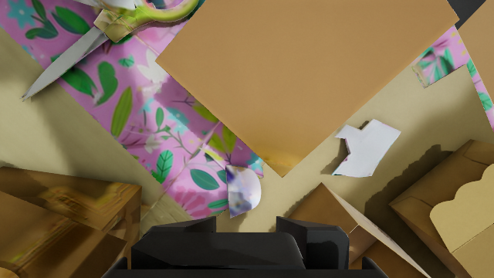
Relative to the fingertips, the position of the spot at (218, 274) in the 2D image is lower.
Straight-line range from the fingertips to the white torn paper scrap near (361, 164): 12.6 centimetres.
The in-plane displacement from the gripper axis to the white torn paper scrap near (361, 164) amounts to 11.3 centimetres right and 4.5 centimetres up.
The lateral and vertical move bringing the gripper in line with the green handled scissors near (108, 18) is 11.4 centimetres left and 17.1 centimetres up.
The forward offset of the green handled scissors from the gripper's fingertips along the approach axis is 0.7 centimetres.
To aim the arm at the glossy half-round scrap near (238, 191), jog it 0.9 centimetres left and 1.3 centimetres up.
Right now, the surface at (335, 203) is 8.5 centimetres from the gripper tips.
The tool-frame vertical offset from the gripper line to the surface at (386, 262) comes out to 6.8 centimetres down.
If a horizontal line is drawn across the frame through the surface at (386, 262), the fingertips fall above it.
